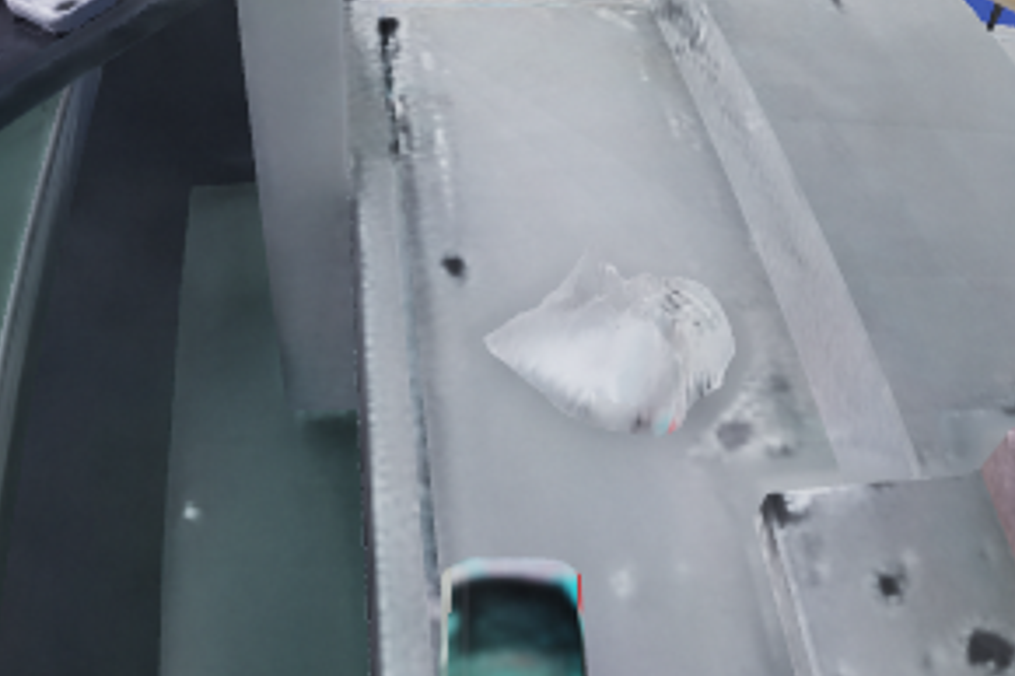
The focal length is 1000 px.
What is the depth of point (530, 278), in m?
0.267
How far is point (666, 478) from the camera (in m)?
0.228
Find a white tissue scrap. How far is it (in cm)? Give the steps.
Pixel: (635, 338)
Endpoints: (558, 287), (696, 400)
Span in pixels = √((696 - 558)² + (400 - 287)²) = 178 px
Physical span ≈ 4.5 cm
Distance from the camera = focal length × physical span / span in pixels = 1000 × 4.5 / 178 = 25.3 cm
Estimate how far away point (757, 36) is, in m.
0.291
